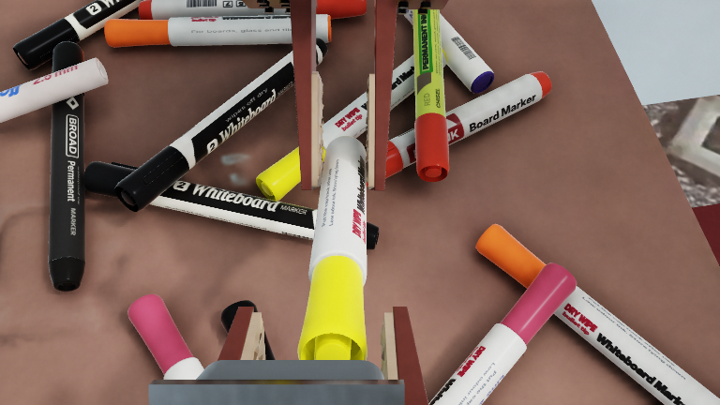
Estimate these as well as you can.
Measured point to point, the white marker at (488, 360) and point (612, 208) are 4.7 inches apart.
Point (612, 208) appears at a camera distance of 13.7 inches.
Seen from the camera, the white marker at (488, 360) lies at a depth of 11.1 inches.
